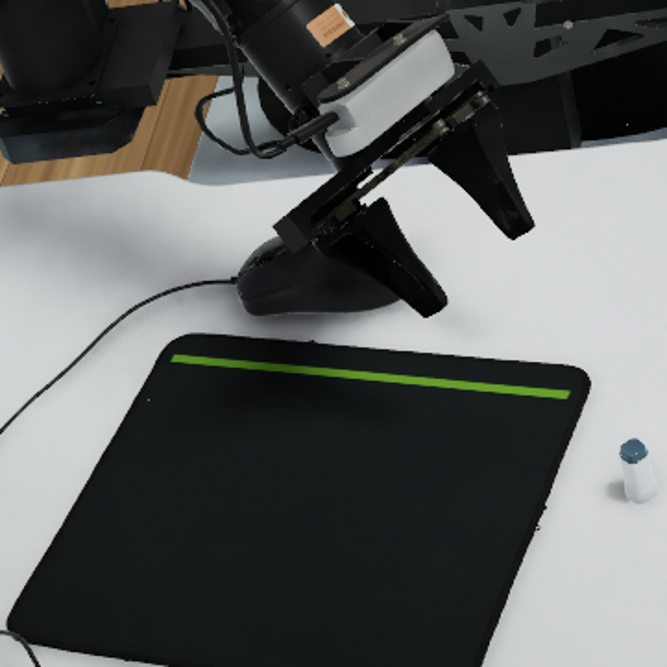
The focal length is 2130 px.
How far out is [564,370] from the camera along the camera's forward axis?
1232 mm

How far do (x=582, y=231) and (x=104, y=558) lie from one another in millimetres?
361

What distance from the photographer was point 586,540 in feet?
3.734

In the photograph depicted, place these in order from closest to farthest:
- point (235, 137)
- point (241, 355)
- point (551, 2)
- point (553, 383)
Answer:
point (553, 383)
point (241, 355)
point (551, 2)
point (235, 137)

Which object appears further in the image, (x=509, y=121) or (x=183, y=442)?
(x=509, y=121)

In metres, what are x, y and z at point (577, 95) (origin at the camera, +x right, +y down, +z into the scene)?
(0.182, -0.178, 1.602)

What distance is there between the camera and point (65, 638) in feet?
3.835

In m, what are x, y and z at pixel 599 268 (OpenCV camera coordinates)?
(0.161, -0.039, 1.294)

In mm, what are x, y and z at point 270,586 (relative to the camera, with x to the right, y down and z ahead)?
(-34, 139, 1162)

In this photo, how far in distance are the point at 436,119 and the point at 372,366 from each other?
0.538 ft

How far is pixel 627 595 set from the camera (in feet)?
3.622

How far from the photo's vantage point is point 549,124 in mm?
1511

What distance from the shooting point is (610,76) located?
63.33 inches

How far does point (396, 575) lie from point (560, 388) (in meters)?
0.157

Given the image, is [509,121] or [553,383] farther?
[509,121]

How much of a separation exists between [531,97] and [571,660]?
532 mm

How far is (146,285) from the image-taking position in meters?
1.386

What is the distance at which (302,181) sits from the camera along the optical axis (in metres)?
1.427

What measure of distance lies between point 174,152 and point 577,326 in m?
1.580

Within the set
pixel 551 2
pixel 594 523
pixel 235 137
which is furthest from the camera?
pixel 235 137

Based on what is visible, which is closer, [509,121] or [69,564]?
[69,564]

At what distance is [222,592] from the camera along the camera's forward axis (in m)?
1.167

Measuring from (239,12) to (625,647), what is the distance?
0.392 meters
